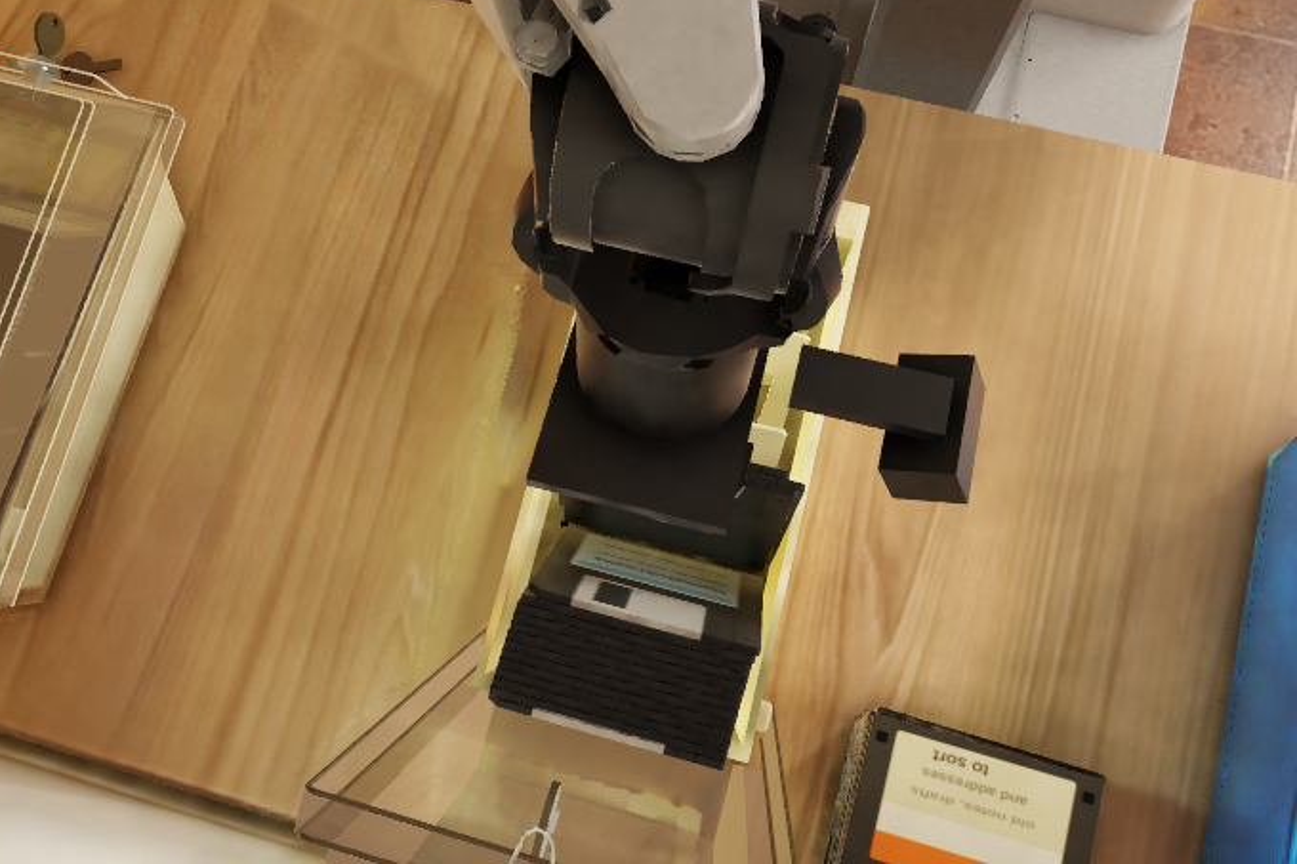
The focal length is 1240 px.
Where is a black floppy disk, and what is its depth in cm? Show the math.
Pixel: (597, 666)
Edges: (503, 642), (739, 707)
Size in pixels = √((739 − 503)² + (707 − 642)²) = 245 px
Physical size ≈ 9.2 cm
Depth = focal length × physical size ÷ size in pixels = 1240 × 9.2 ÷ 245 = 46.6 cm
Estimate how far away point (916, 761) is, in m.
0.50
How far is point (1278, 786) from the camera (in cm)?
47.9
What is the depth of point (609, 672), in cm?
47.0
